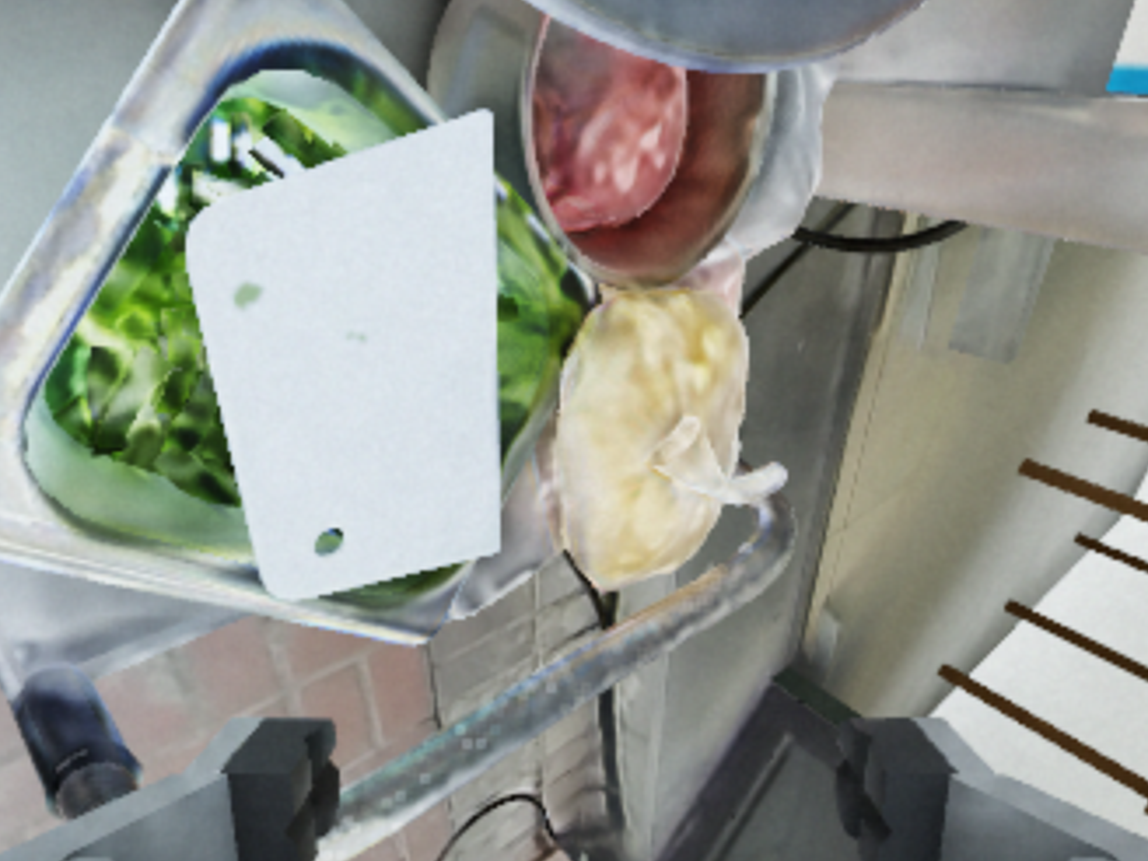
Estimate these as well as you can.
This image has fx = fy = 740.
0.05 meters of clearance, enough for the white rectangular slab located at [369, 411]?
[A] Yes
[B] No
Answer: [B] No
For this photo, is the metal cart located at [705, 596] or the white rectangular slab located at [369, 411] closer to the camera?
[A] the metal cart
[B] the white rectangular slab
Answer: [B] the white rectangular slab
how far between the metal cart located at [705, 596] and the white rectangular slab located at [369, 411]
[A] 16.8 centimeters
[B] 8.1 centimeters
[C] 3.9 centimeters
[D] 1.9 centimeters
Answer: [A] 16.8 centimeters
